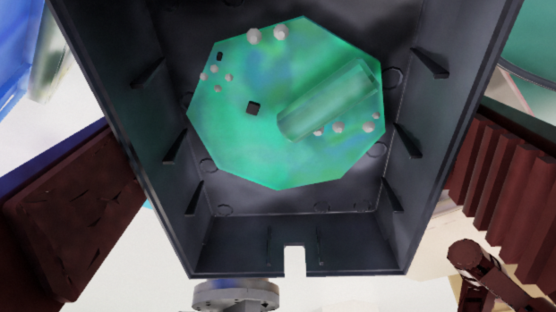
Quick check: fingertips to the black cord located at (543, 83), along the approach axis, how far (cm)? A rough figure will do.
13
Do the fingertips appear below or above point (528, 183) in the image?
above
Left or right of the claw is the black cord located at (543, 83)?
right
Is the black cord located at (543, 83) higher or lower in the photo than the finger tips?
higher
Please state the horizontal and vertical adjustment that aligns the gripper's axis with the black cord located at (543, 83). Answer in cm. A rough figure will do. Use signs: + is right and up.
[18, -2]
